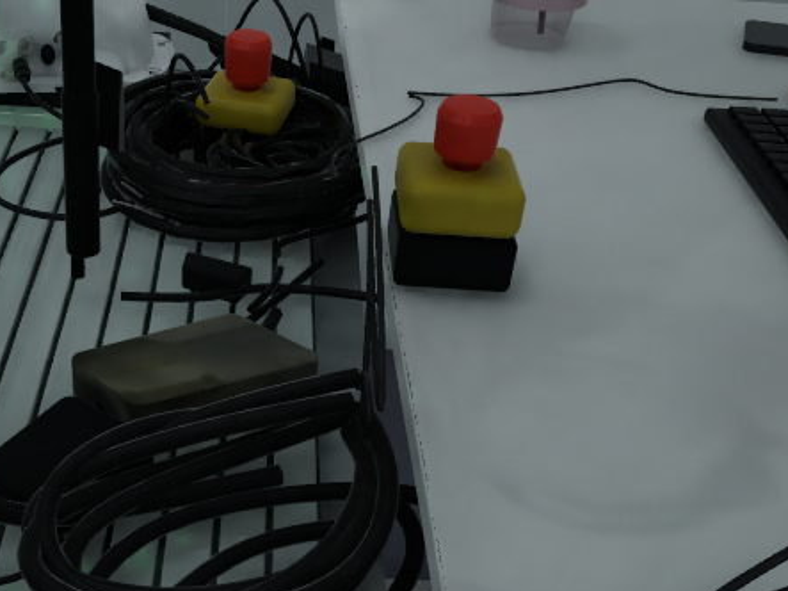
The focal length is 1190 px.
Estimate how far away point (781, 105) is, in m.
1.046
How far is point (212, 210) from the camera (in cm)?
90.5
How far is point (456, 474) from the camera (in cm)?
59.6
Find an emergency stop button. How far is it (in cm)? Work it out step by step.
Pixel: (445, 242)
Endpoints: (451, 288), (464, 94)
Size in the image = √((464 - 451)² + (288 - 94)²) = 194 px
Physical size ≈ 11.6 cm
Depth = focal length × physical size / size in the image = 1190 × 11.6 / 194 = 71.2 cm
